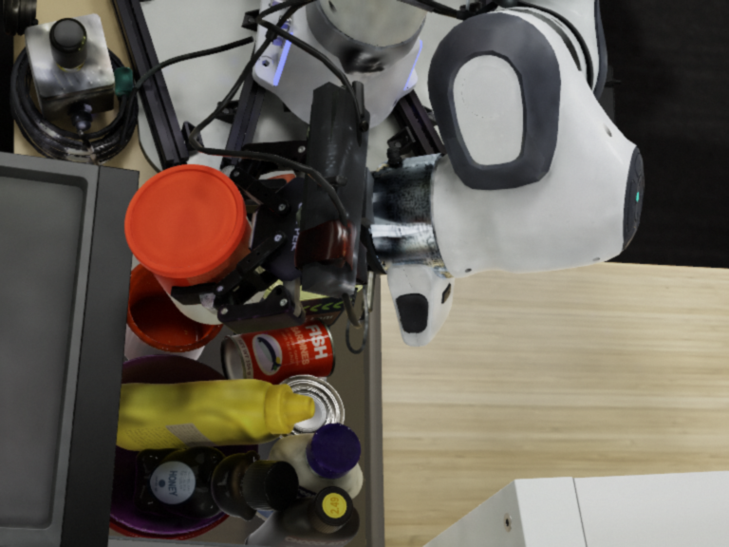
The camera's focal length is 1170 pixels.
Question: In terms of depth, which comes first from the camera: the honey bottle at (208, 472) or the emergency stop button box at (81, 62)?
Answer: honey bottle

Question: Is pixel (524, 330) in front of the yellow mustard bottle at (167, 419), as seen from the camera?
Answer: no

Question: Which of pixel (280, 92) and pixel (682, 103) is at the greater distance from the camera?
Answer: pixel (682, 103)

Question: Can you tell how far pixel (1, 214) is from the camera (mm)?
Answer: 936

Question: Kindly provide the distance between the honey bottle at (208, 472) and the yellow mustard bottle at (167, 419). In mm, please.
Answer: 54

